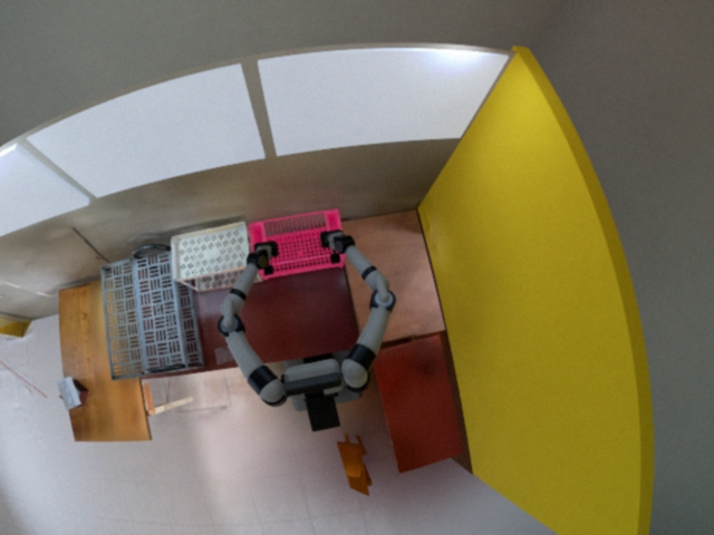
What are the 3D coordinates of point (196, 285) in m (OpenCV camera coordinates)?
(-0.860, 0.099, 1.698)

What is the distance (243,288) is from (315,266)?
0.614m

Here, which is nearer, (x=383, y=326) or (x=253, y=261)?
(x=383, y=326)

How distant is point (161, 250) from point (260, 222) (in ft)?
1.684

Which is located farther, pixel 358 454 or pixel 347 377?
pixel 358 454

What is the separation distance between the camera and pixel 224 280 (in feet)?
5.743

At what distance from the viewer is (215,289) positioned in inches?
67.64

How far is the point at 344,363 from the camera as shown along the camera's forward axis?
1.056 meters

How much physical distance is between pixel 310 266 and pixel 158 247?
79.1 cm

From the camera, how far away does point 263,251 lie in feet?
4.317

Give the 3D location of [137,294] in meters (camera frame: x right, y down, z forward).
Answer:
(-1.047, 0.131, 1.398)

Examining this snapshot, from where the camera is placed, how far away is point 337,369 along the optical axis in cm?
113.1

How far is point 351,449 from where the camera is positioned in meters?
1.870

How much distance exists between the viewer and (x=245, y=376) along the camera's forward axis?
1023 millimetres

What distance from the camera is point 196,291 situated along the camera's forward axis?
167.5 centimetres

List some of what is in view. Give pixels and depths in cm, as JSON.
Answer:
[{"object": "grey shelf", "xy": [104, 268], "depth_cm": 141.4}, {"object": "grey shoe rack", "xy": [183, 346], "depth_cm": 138.1}, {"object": "orange stool", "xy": [355, 477], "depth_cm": 182.5}]

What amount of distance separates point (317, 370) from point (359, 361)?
0.558ft
